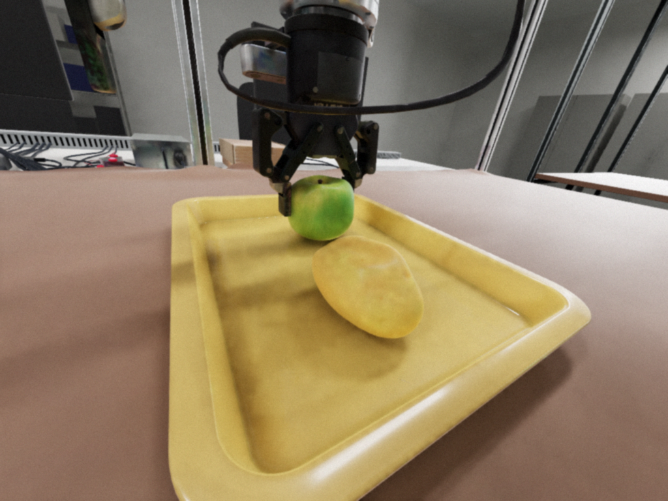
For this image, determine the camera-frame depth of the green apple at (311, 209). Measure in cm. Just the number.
26.0
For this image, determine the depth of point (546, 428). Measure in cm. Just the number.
12.9
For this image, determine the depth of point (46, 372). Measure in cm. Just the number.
12.9
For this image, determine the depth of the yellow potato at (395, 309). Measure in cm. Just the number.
14.0
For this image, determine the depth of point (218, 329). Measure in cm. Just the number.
15.2
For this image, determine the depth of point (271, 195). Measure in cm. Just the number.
35.7
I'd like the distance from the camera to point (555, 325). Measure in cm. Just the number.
15.3
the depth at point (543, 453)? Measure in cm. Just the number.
11.8
